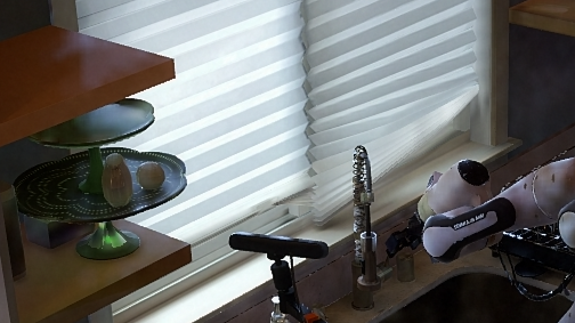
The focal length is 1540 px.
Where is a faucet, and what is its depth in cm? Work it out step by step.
Position in the image: (367, 264)
Opposite edges: (358, 146), (369, 292)
Span in pixels = sqrt((369 - 358)^2 + (292 - 146)^2) = 146 px
Actual span: about 32.0 cm
Depth = focal length * actual span / span in pixels = 1540 * 32.0 / 146 = 337.5 cm
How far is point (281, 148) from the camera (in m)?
3.46
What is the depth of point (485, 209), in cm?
295.6
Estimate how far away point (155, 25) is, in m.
3.04
